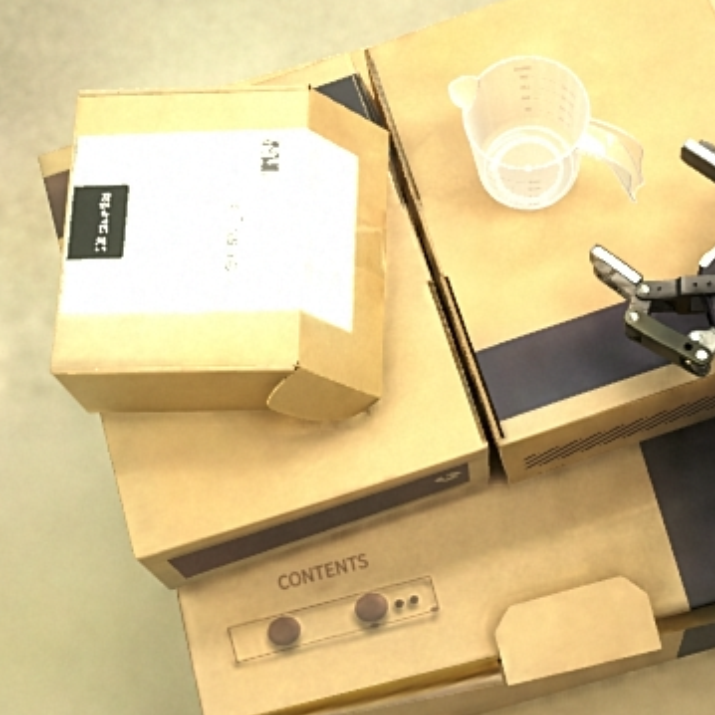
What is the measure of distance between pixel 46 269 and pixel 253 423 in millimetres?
952

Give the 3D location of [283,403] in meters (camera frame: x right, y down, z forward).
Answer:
(-0.047, 0.029, 0.954)

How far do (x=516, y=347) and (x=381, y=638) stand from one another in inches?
9.12

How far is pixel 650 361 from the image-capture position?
0.985 meters

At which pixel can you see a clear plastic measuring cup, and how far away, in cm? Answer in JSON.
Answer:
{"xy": [520, 106], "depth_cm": 103.0}

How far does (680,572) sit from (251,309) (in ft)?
1.180

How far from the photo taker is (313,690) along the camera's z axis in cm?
105.2

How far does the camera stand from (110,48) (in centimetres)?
198.7

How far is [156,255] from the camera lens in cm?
96.4

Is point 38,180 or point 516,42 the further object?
point 38,180

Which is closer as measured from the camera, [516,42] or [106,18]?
[516,42]

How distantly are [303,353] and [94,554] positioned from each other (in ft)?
2.919

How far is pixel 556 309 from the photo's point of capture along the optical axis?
3.302 ft

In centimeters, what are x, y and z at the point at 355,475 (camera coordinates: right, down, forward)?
(-0.1, 7.7, 98.3)

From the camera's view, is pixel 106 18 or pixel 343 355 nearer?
pixel 343 355

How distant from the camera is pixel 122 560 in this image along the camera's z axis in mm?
1742

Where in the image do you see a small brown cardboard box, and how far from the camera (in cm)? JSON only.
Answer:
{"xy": [287, 198], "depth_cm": 96.5}

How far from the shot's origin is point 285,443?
998 mm

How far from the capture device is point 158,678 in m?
1.687
